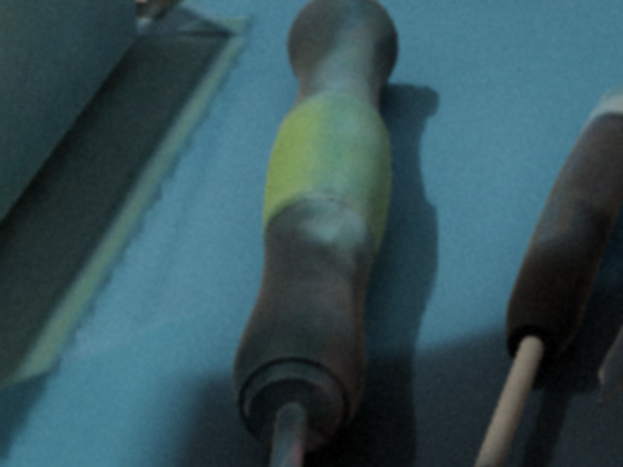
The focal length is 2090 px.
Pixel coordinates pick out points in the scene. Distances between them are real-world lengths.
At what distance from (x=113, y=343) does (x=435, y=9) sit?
113mm

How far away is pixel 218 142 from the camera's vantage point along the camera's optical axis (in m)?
0.274

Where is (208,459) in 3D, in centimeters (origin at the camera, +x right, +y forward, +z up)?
(-1.0, 20.2, -2.2)

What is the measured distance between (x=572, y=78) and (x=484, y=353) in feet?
0.267

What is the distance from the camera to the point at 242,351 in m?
0.197

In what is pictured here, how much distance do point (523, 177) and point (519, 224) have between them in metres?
0.014

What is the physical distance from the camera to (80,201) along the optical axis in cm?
25.9

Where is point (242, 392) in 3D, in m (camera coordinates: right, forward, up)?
(-0.006, 0.195, -0.015)

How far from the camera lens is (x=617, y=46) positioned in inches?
11.87

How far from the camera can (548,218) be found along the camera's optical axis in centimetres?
22.9

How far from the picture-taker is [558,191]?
23.6 cm

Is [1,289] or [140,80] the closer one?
[1,289]

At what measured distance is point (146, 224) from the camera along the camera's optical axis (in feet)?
0.826

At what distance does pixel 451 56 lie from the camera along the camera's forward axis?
0.300 metres
